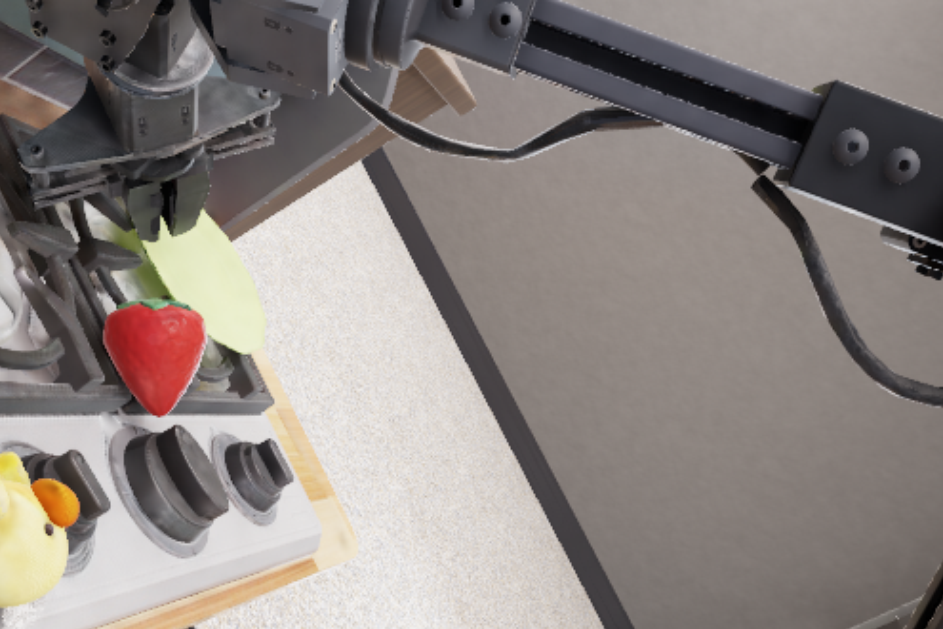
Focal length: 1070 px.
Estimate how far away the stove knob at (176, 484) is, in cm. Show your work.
True span ≈ 4.5 cm
Opposite edges: (142, 434), (206, 529)
Apparent span = √((206 - 142)² + (529 - 434)²) = 115 px
Depth = focal length × true span / apparent span = 1070 × 4.5 / 115 = 41.9 cm
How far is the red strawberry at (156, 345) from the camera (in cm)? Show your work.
True span ≈ 4.0 cm
Opposite edges: (118, 306), (192, 381)
Apparent span = √((192 - 118)² + (381 - 306)²) = 105 px
Depth = focal length × true span / apparent span = 1070 × 4.0 / 105 = 40.8 cm
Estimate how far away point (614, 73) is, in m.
0.296
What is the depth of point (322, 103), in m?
0.578
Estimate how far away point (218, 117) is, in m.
0.410
